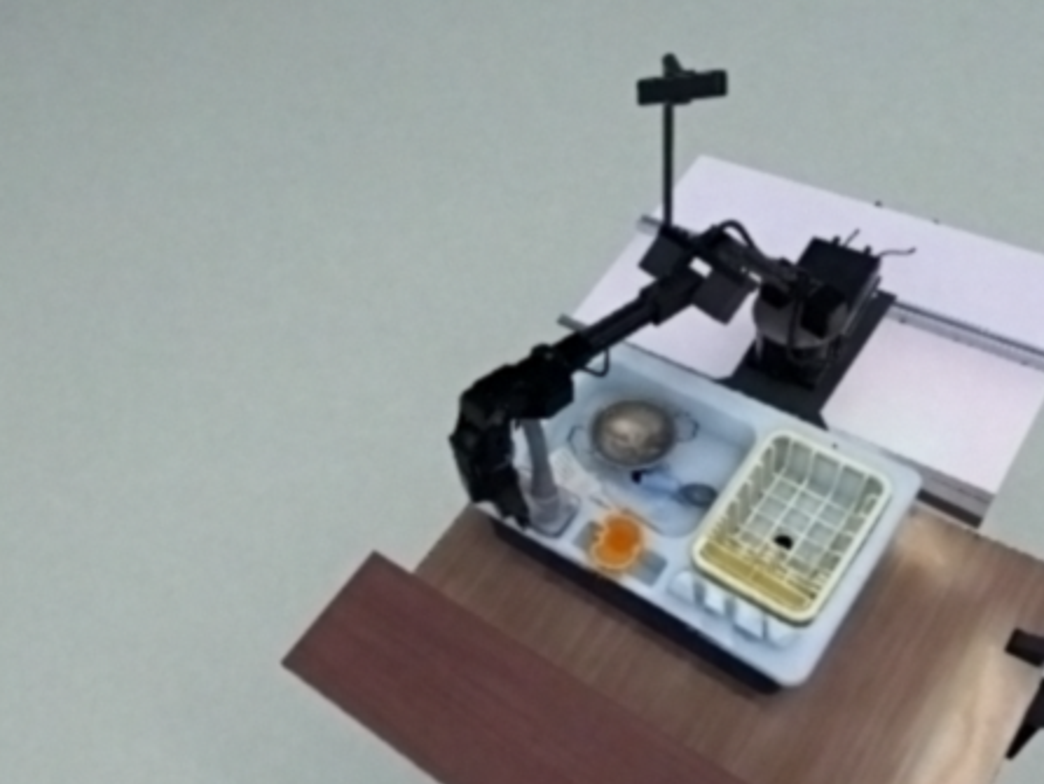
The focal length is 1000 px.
1. Edge to edge, how wide is the yellow dish rack, in inches? Round it. Tell me briefly.
That'd be about 5 inches.
2. what depth is the metal colander at
Use inches. Round it. Tell me briefly.
Approximately 46 inches.
3. What's the camera depth reading for the orange pumpkin, in inches? Round it. Tell me briefly.
The orange pumpkin sits about 39 inches away.
